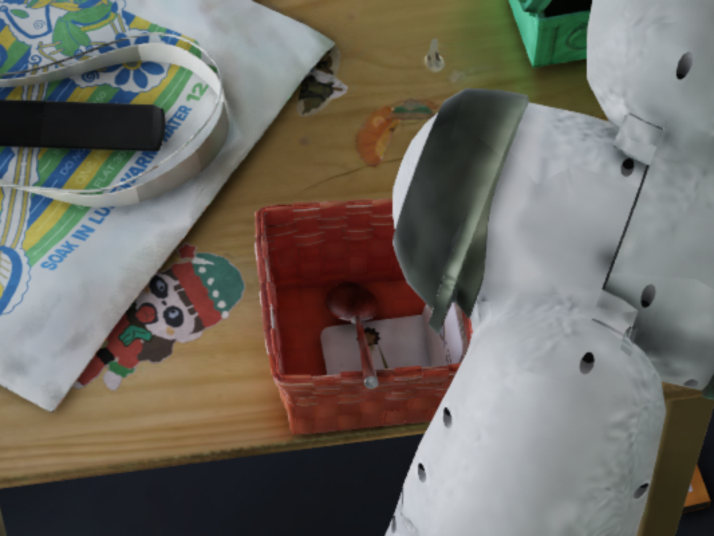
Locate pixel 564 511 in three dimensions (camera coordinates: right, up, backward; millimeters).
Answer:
(91, -107, -976)

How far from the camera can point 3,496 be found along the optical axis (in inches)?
78.34

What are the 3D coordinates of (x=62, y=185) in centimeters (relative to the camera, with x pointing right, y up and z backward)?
(-20.4, 5.7, -153.0)

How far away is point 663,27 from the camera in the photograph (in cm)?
100.0

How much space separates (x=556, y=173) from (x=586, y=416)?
0.123 metres

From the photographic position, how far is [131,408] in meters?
1.440

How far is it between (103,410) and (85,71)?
27.3 centimetres

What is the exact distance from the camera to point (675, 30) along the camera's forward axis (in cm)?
99.7

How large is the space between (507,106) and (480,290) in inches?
3.53

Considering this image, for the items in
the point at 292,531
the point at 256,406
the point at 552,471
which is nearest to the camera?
the point at 552,471

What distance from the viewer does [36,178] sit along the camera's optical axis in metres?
1.533

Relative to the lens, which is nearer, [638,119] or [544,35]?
[638,119]

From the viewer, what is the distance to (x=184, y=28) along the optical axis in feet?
5.229

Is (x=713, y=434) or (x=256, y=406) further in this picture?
(x=713, y=434)

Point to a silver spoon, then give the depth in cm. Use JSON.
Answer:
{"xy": [361, 299], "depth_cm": 147.7}

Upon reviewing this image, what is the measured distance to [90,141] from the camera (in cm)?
153.2

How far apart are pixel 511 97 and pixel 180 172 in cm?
49.5

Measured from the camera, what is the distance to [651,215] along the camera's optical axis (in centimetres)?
101.8
